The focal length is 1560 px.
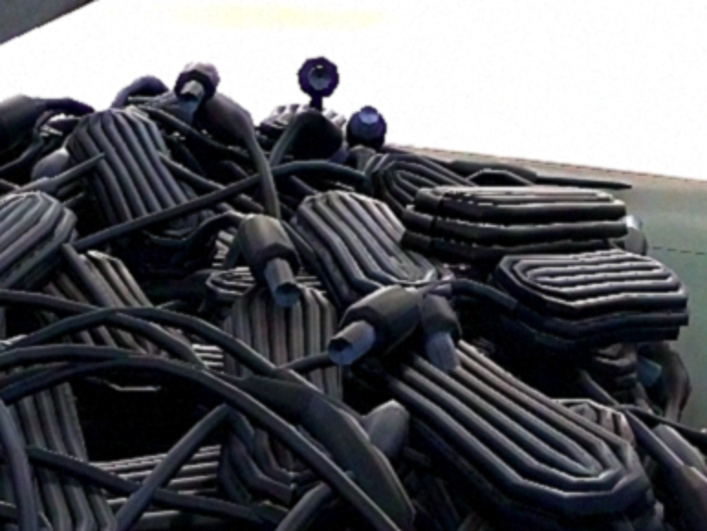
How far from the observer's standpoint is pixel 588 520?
0.231 meters

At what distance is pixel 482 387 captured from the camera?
10.87 inches

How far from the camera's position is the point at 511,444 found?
0.250m

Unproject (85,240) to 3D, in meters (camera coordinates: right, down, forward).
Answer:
(-0.059, -0.005, 0.341)

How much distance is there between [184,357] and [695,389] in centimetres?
15.9

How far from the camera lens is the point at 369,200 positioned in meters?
0.366

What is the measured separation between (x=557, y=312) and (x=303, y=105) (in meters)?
0.163

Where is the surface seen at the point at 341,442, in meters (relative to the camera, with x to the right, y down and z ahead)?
(-0.002, 0.030, 0.265)

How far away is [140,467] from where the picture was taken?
27.9 cm

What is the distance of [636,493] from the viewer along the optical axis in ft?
0.756

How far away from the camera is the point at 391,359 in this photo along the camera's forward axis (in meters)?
0.300

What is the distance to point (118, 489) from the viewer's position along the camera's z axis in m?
0.250

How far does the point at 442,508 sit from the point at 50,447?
2.68 inches

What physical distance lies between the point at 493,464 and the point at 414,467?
0.100ft

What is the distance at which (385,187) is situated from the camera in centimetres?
37.7

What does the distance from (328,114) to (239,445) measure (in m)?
0.191

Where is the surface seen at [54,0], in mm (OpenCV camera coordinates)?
(-228, -202, 1182)
